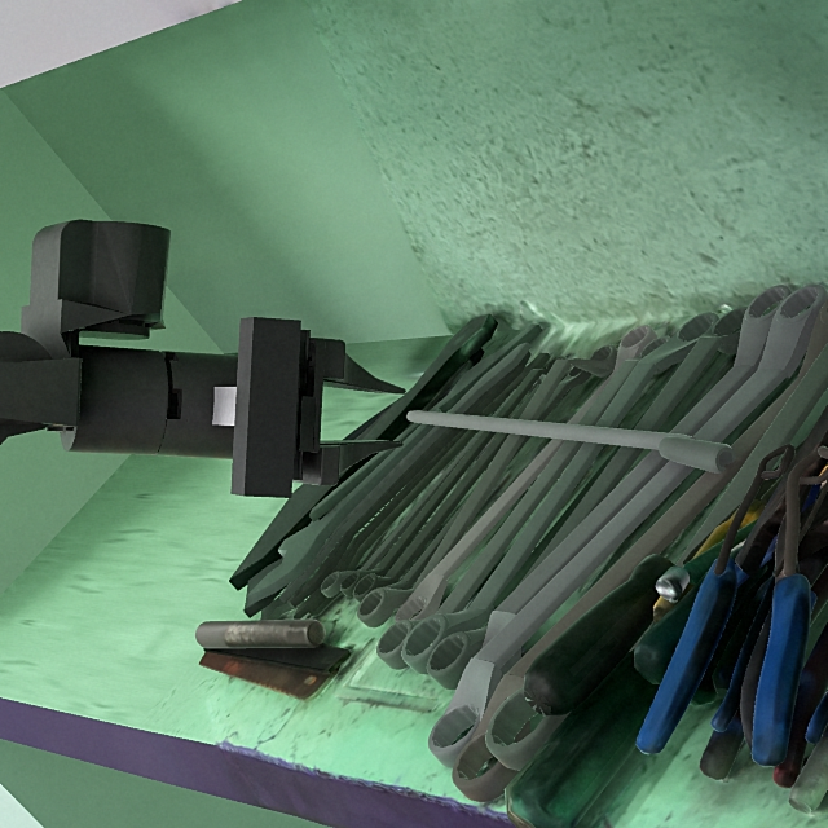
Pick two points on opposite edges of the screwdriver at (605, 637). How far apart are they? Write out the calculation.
Physical size: about 2.9 cm
Opposite edges: (582, 614), (624, 657)
Apparent size = sqrt((624 - 582)^2 + (657 - 614)^2) = 60 px
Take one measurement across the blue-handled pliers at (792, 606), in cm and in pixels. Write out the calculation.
Physical size: about 1.8 cm
Opposite edges: (772, 603), (813, 609)
Apparent size = sqrt((813 - 772)^2 + (609 - 603)^2) = 41 px
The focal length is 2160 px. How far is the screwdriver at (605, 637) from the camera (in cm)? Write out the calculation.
Depth = focal length * physical size / apparent size = 2160 * 2.9 / 60 = 104.4 cm
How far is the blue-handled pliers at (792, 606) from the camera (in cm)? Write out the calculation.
Depth = focal length * physical size / apparent size = 2160 * 1.8 / 41 = 94.8 cm
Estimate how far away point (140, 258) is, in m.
1.138
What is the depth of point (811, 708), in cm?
95.5
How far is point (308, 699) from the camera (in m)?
1.293
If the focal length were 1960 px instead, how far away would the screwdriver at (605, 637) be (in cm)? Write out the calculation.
Depth = focal length * physical size / apparent size = 1960 * 2.9 / 60 = 94.7 cm
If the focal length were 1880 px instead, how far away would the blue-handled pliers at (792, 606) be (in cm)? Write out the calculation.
Depth = focal length * physical size / apparent size = 1880 * 1.8 / 41 = 82.5 cm
